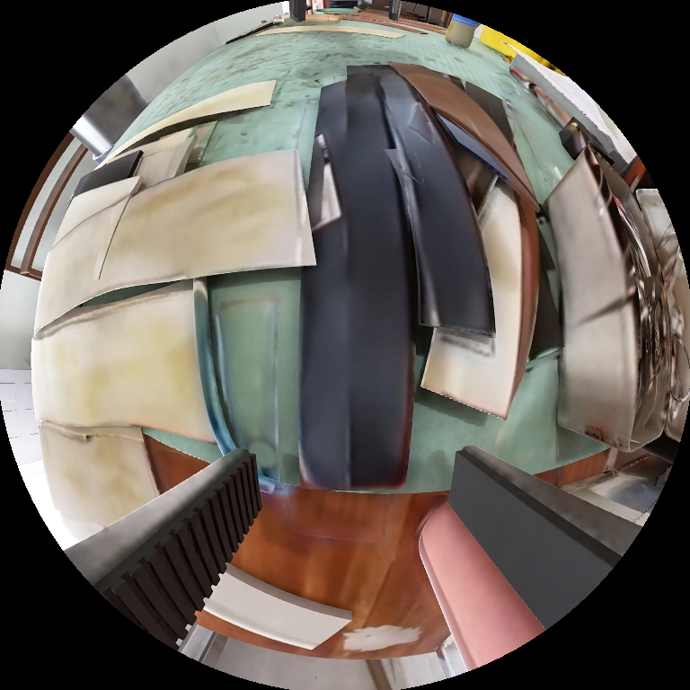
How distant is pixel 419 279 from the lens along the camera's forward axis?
8.5 centimetres

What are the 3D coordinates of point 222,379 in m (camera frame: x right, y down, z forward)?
(-0.060, 0.017, 0.107)

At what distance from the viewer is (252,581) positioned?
9.4 cm

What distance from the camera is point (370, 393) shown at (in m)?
0.093

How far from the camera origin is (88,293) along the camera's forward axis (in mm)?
85

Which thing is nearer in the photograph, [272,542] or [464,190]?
[464,190]

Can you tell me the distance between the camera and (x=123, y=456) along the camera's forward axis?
0.094 m

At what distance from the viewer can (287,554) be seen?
101 millimetres

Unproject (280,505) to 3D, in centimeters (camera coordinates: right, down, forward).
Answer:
(-3.4, 8.4, 10.4)

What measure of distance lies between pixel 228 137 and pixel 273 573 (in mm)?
310

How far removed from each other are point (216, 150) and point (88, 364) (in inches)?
6.84

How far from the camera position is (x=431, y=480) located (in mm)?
103

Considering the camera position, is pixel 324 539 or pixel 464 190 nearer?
pixel 464 190

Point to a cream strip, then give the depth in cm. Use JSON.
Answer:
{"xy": [210, 238], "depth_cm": 10.1}

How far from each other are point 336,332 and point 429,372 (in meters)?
0.040

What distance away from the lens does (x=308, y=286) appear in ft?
0.343

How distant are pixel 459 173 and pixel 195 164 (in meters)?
0.176

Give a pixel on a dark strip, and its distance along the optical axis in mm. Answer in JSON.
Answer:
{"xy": [357, 261], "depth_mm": 97}

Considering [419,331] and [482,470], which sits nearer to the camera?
[482,470]
